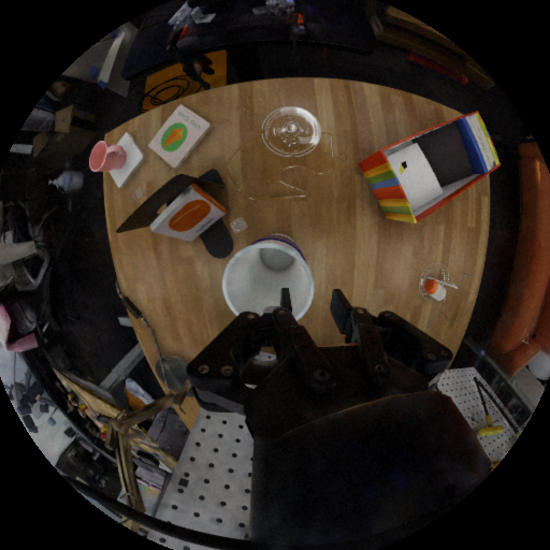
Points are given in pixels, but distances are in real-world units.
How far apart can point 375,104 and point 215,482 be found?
615 mm

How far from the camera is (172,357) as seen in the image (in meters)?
0.44

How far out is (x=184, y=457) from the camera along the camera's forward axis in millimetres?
162

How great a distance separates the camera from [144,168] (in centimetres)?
30.5

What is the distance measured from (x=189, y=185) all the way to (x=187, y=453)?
0.34 meters

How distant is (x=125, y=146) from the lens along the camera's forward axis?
0.28 m

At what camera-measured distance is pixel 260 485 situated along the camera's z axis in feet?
0.10

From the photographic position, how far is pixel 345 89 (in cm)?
23.4

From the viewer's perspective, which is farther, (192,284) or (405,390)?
(192,284)

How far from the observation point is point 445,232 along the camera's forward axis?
0.30 metres

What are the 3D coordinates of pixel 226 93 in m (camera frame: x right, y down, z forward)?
(-0.088, -0.326, 0.252)

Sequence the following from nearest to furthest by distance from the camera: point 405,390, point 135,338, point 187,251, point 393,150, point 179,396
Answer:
point 405,390
point 393,150
point 187,251
point 179,396
point 135,338

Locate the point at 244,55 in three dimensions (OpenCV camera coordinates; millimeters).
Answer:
(-82, -586, 303)

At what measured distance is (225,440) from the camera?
206mm

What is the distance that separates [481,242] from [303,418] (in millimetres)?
543

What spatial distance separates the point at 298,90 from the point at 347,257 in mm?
313
